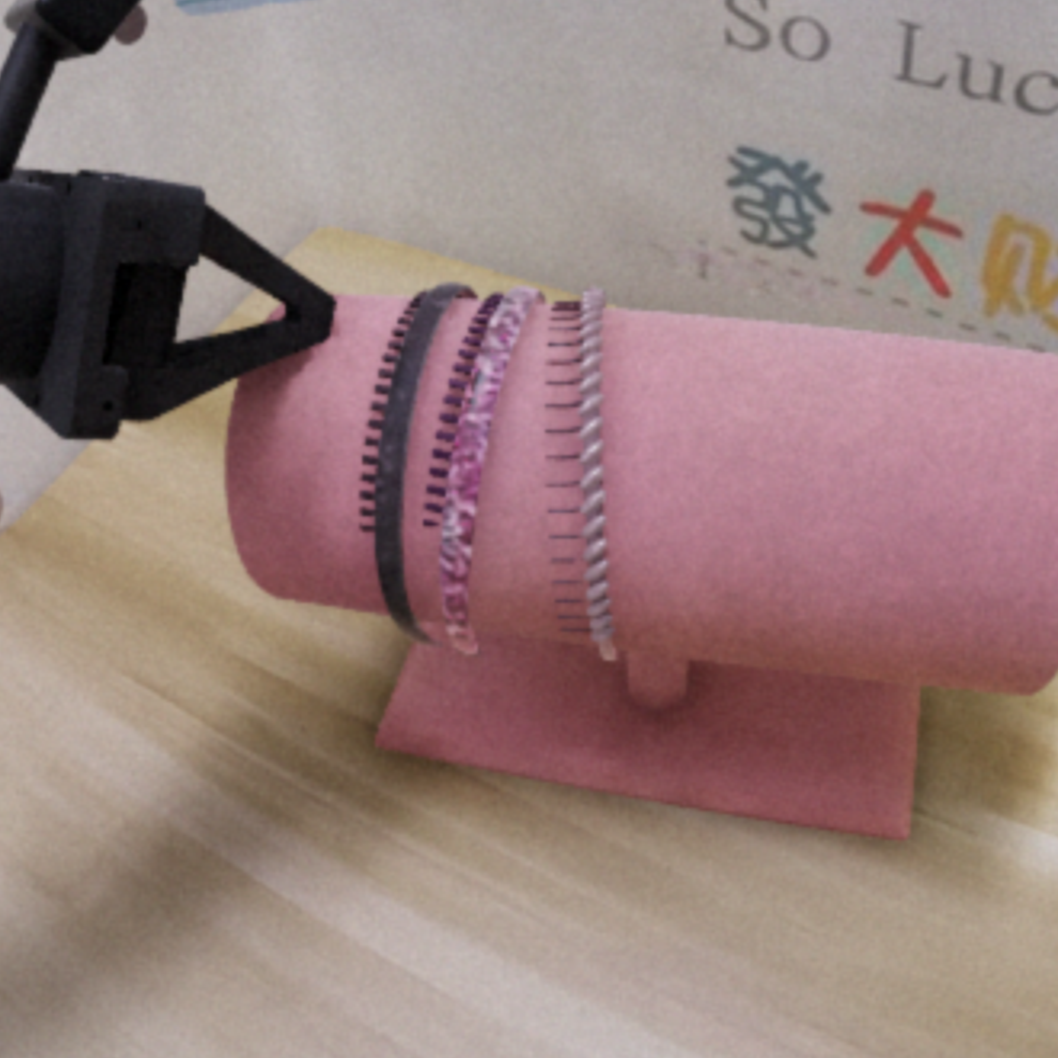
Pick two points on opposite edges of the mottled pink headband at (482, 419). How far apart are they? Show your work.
Actual size ≈ 10.6 cm
Edge pixels: (445, 620), (505, 295)
Apparent size = √((505 - 445)² + (620 - 295)²) = 330 px
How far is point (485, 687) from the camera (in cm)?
47.0
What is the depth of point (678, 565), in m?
0.296
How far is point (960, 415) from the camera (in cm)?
27.2
